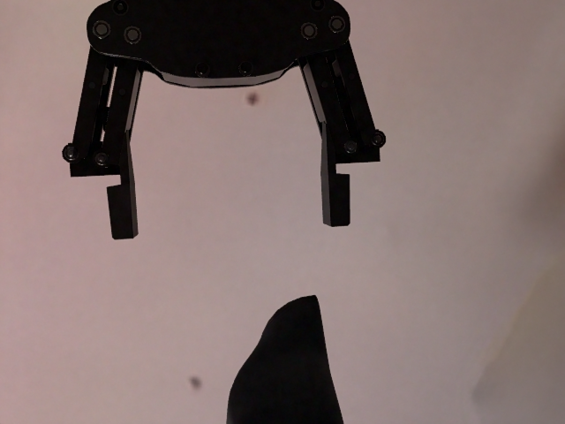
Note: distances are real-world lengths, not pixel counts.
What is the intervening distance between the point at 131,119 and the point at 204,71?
1.47 inches

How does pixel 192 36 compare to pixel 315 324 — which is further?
pixel 315 324

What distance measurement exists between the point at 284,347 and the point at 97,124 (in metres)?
0.114

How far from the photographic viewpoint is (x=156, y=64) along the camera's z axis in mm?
198

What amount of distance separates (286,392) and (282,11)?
128 mm

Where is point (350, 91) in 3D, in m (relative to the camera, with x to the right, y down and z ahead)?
(0.025, -0.043, 0.211)

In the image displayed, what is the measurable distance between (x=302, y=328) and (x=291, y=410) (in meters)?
0.085

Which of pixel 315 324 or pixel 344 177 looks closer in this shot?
pixel 344 177

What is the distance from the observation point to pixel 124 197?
20.5 cm

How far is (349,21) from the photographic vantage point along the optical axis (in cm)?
20.6

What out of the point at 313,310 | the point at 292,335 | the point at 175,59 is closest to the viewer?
the point at 175,59

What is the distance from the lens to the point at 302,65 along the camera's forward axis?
0.734 feet

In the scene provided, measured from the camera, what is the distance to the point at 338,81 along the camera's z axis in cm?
22.6

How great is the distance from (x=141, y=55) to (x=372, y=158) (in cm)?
9.0

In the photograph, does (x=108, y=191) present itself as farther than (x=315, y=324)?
No

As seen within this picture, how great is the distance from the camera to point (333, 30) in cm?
20.5

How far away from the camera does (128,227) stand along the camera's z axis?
20.6 cm

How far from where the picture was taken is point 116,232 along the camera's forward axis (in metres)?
0.206

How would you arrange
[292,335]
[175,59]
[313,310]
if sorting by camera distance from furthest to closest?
[313,310], [292,335], [175,59]

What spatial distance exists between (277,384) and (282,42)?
4.61 inches

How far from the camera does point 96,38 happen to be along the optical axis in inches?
7.70

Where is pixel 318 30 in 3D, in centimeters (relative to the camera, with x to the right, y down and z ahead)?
(1.2, -6.3, 20.4)

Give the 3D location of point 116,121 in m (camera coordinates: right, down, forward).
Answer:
(-0.057, -0.031, 0.203)
